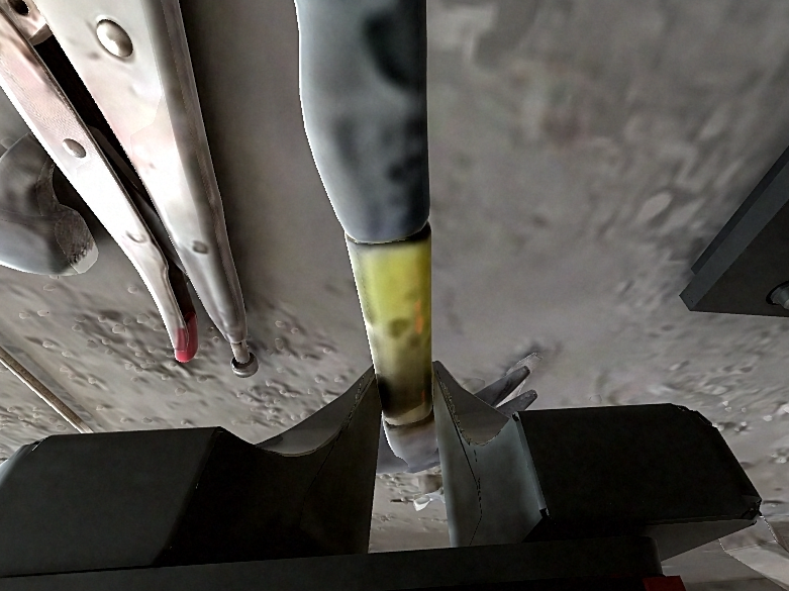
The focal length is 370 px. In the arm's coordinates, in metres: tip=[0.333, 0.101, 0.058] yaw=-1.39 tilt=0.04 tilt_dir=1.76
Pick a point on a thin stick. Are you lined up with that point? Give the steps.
Thin stick: pixel (13, 367)
Spot straight below the gripper: (409, 276)
Error right in the image ≈ -0.235 m
Error up in the image ≈ -0.063 m
Image right, in the arm's axes = (cos(yaw), sin(yaw)) = (cos(-1.39), sin(-1.39)) = (0.180, -0.984)
Image up, in the arm's axes = (-sin(yaw), cos(yaw)) = (0.984, 0.180)
Move = error right · image right + error up · image up = -0.235 · (0.180, -0.984) + (-0.063) · (0.984, 0.180) = (-0.104, 0.220) m
Goal = tip + move = (0.333, 0.101) + (-0.104, 0.220) = (0.229, 0.321) m
Length of the move = √((-0.104)² + 0.220²) = 0.243 m
Lined up (within 0.02 m)? 0.243 ≥ 0.02, so no
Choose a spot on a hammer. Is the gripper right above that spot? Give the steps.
Hammer: pixel (32, 243)
Spot straight below the gripper: (409, 276)
Error right in the image ≈ -0.139 m
Error up in the image ≈ 0.036 m
Image right, in the arm's axes = (cos(yaw), sin(yaw)) = (cos(-1.39), sin(-1.39)) = (0.180, -0.984)
Image up, in the arm's axes = (-sin(yaw), cos(yaw)) = (0.984, 0.180)
Move = error right · image right + error up · image up = -0.139 · (0.180, -0.984) + 0.036 · (0.984, 0.180) = (0.010, 0.143) m
Goal = tip + move = (0.333, 0.101) + (0.010, 0.143) = (0.343, 0.244) m
Length of the move = √(0.010² + 0.143²) = 0.143 m
Lined up (within 0.02 m)? 0.143 ≥ 0.02, so no
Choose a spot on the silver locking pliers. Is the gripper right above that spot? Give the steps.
Silver locking pliers: pixel (52, 8)
Spot straight below the gripper: (409, 276)
Error right in the image ≈ -0.084 m
Error up in the image ≈ 0.104 m
Image right, in the arm's axes = (cos(yaw), sin(yaw)) = (cos(-1.39), sin(-1.39)) = (0.180, -0.984)
Image up, in the arm's axes = (-sin(yaw), cos(yaw)) = (0.984, 0.180)
Move = error right · image right + error up · image up = -0.084 · (0.180, -0.984) + 0.104 · (0.984, 0.180) = (0.087, 0.101) m
Goal = tip + move = (0.333, 0.101) + (0.087, 0.101) = (0.420, 0.202) m
Length of the move = √(0.087² + 0.101²) = 0.133 m
Lined up (within 0.02 m)? 0.133 ≥ 0.02, so no
